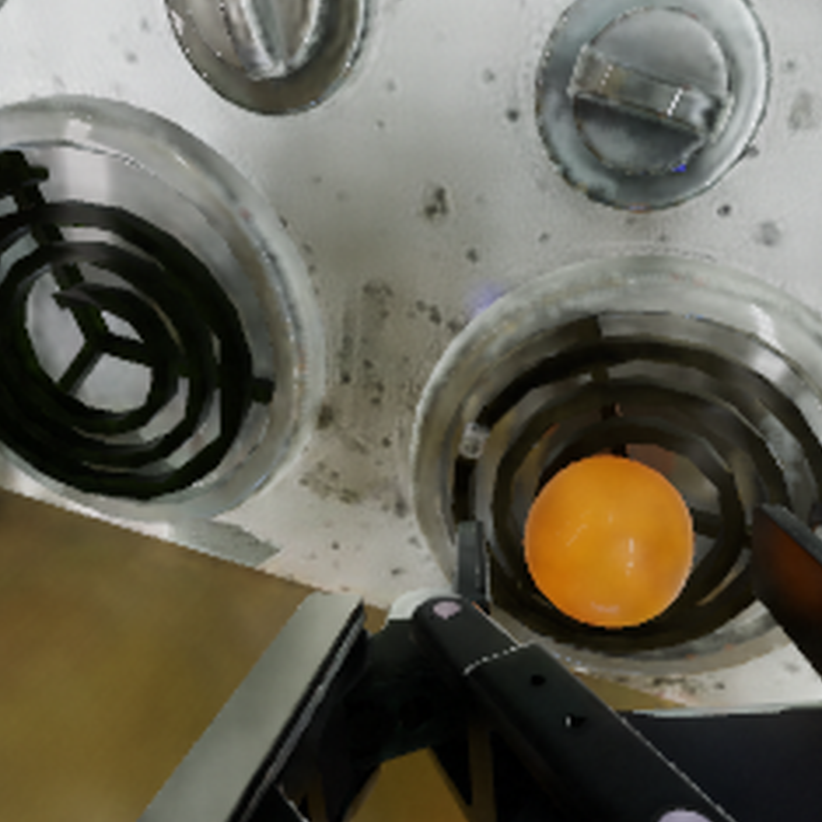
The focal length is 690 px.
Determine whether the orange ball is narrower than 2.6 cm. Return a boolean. false
